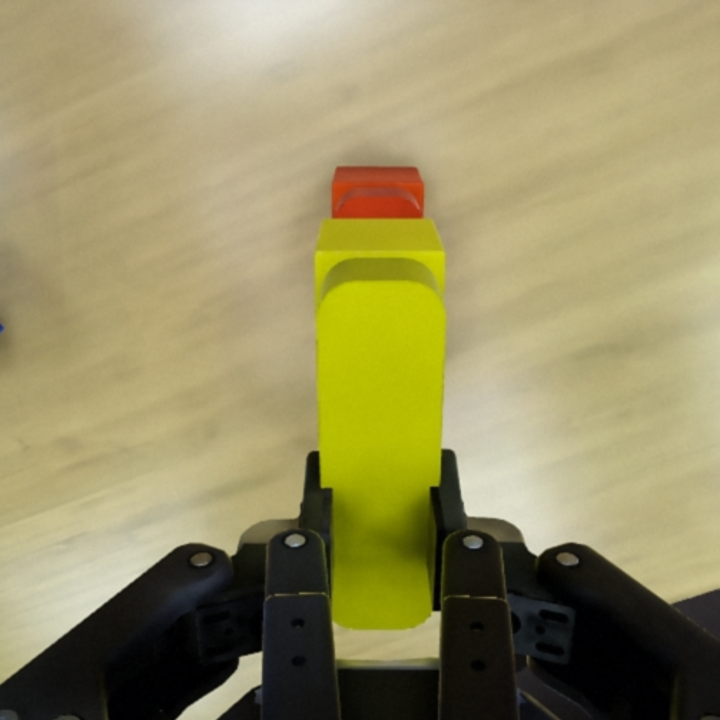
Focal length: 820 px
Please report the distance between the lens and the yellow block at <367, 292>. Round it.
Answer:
about 17 cm
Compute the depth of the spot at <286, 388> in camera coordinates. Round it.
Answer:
about 34 cm
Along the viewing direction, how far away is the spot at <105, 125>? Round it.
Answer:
about 30 cm
